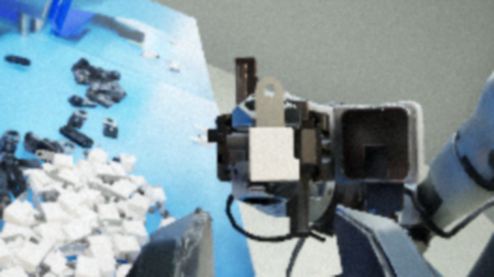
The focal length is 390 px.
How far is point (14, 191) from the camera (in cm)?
27.6
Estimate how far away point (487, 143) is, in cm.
25.1
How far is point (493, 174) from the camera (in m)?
0.256
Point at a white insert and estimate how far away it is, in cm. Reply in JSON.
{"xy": [274, 160], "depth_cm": 12.3}
